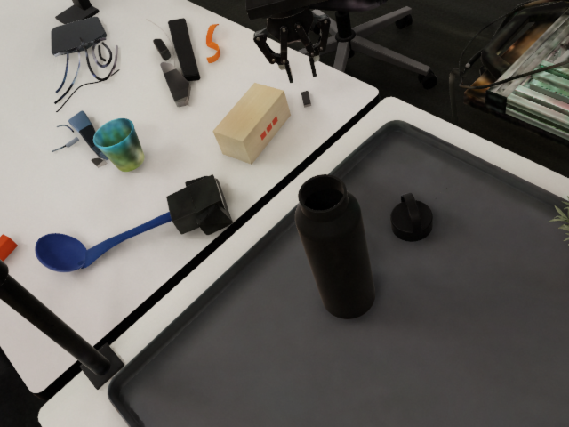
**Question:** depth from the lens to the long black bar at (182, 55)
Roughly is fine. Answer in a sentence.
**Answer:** The long black bar at (182, 55) lies at roughly 120 cm from the camera.

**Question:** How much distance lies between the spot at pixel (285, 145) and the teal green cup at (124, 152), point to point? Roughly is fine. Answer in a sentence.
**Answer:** In the real scene, the spot at pixel (285, 145) and the teal green cup at (124, 152) are separated by 29 cm, point to point.

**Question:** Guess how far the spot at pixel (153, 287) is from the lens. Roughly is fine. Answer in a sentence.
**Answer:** In camera coordinates, the spot at pixel (153, 287) has a depth of 86 cm.

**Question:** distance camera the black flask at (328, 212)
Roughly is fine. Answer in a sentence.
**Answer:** The black flask at (328, 212) appears at a camera distance of 58 cm.

